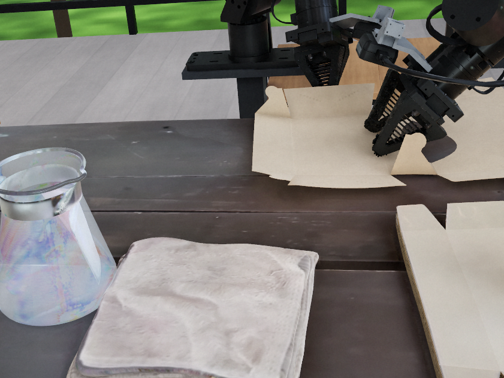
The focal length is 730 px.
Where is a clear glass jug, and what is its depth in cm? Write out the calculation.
Position in the image: (42, 242)
Edge pixels: (9, 156), (58, 324)
Size in pixels = sqrt((58 - 9)^2 + (324 - 156)^2) = 175 px
True size ≈ 15.5 cm
Distance = focal length * true size / size in pixels = 730 * 15.5 / 175 = 64.7 cm
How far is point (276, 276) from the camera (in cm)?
64.2
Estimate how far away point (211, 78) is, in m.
1.16
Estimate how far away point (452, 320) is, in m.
0.57
